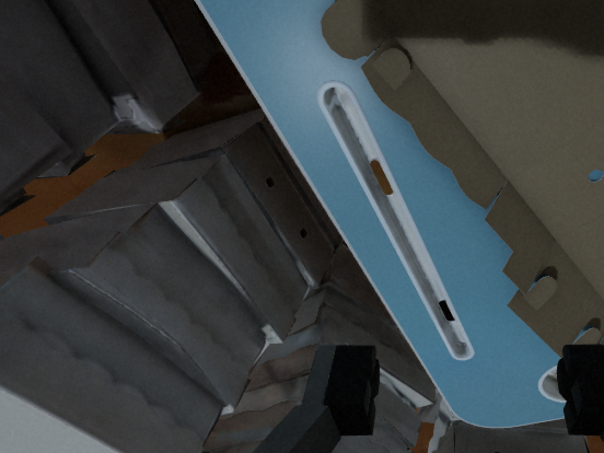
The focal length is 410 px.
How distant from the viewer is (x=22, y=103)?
332 mm

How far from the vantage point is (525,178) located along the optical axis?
23.3 cm

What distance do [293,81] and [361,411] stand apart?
19.6cm

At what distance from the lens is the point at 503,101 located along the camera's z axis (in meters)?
0.208

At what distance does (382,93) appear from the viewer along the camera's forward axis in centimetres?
21.4

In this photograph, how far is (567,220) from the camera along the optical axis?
241mm

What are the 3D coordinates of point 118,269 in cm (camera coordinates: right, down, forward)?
(-11.1, 3.0, 36.2)

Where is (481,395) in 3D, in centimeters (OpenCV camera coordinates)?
(20.1, 18.4, 39.8)

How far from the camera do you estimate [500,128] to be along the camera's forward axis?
0.219 m

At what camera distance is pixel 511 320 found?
12.52 inches

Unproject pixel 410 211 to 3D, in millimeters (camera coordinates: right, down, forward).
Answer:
(84, -11, 278)

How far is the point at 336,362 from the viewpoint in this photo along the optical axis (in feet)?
0.344

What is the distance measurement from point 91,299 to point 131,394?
78mm

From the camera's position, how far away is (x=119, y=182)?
47.7 cm
